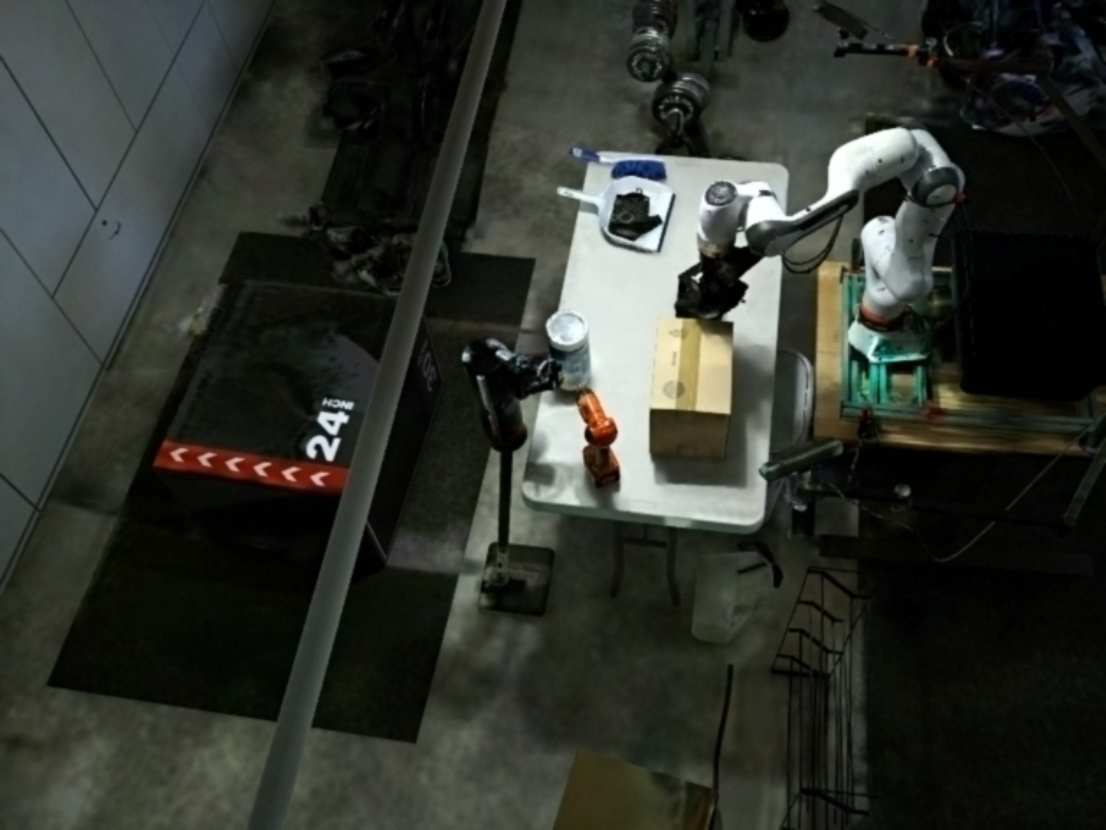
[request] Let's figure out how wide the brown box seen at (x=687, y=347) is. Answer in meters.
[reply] 0.2
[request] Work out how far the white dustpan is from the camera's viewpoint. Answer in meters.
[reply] 3.2
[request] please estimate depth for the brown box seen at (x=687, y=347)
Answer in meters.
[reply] 2.7
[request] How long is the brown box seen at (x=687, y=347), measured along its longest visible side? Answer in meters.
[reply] 0.3
